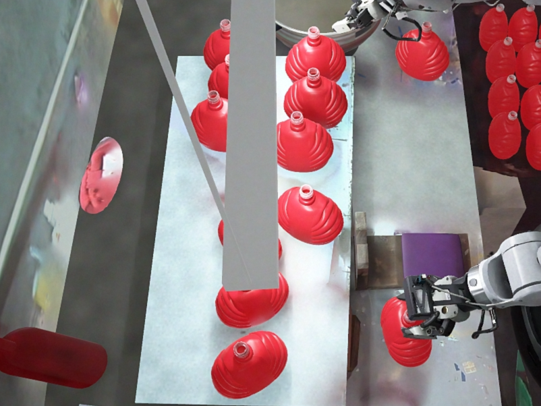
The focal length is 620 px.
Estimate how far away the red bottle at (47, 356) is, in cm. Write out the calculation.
Physical size: about 8.9 cm
Opposite edges: (43, 381), (53, 331)
Apparent size = sqrt((53 - 43)^2 + (381 - 331)^2) = 51 px
Depth = focal length * physical size / apparent size = 620 * 8.9 / 51 = 108.2 cm
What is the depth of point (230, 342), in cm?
114.1
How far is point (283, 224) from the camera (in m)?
1.187
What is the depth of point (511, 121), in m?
1.756
